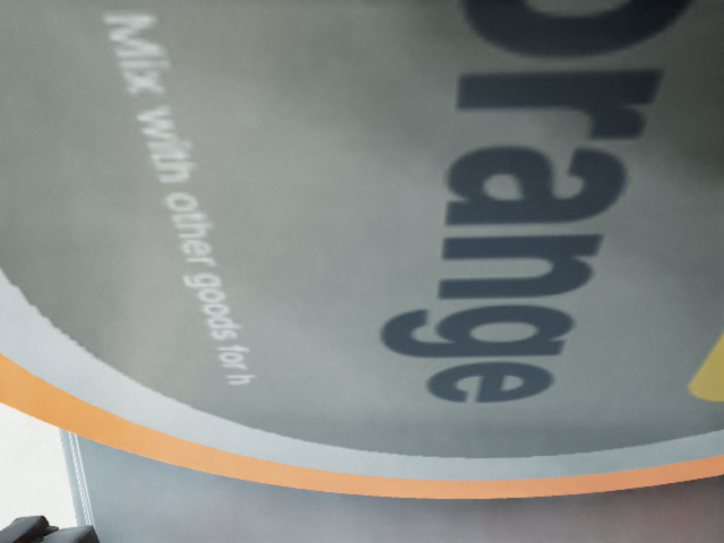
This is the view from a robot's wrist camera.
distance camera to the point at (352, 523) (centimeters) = 12
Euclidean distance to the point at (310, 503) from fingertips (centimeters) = 2
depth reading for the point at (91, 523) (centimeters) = 12
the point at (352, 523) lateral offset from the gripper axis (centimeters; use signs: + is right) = -1
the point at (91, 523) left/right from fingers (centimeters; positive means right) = -4
